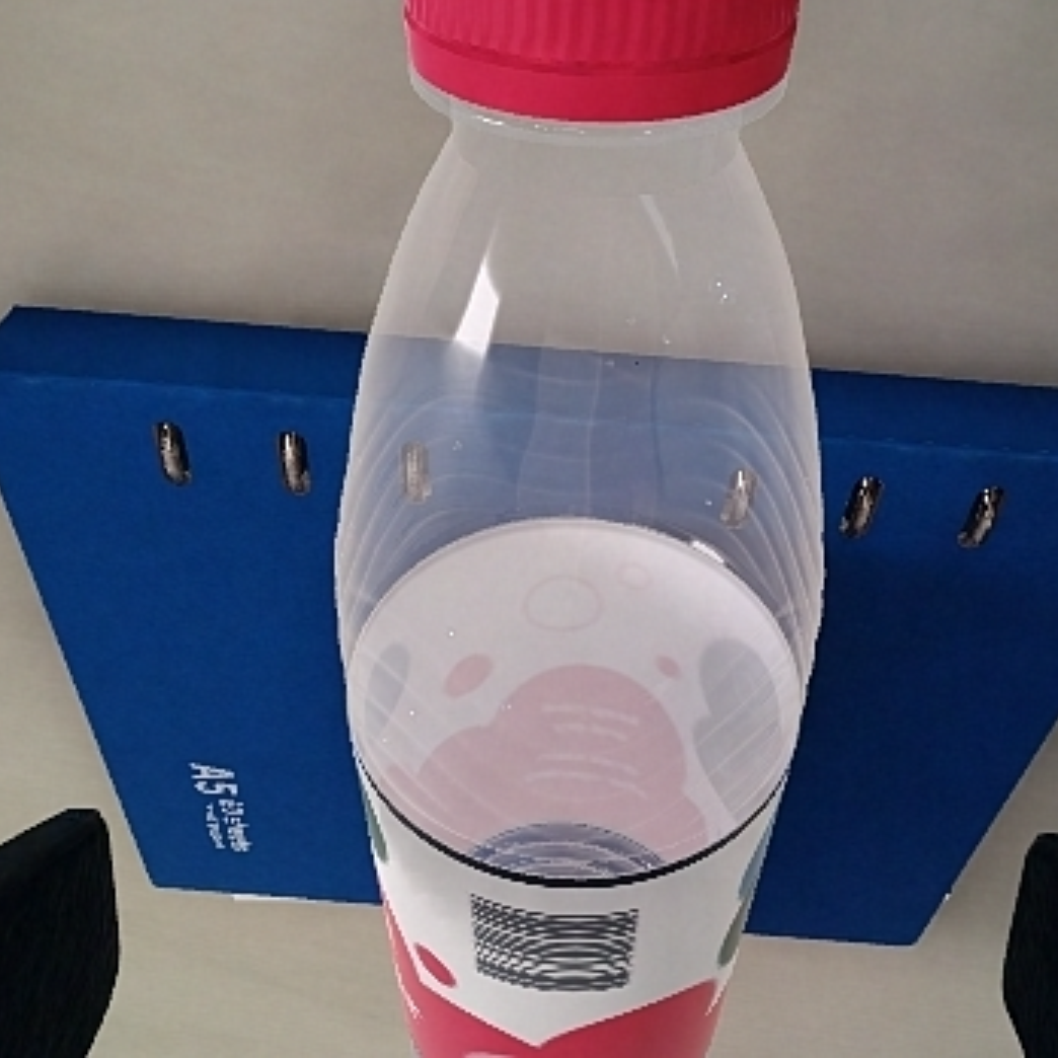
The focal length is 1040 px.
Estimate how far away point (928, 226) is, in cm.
15.7
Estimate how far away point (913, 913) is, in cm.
24.6
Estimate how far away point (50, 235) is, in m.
0.17
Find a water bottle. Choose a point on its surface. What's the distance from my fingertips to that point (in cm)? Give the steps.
Where the fingertips would meet: at (559, 895), depth ≈ 11.9 cm
Water bottle: at (545, 828), depth ≈ 11.5 cm
Forward = object depth - fingertip depth = 11.5 - 11.9 = -0.4 cm
Right of the fingertips ≈ -0.2 cm
Down from the fingertips ≈ -0.9 cm
Total distance = √(forward² + right² + down²) = √((-0.4)² + (-0.2)² + (-0.9)²) = 1.0 cm
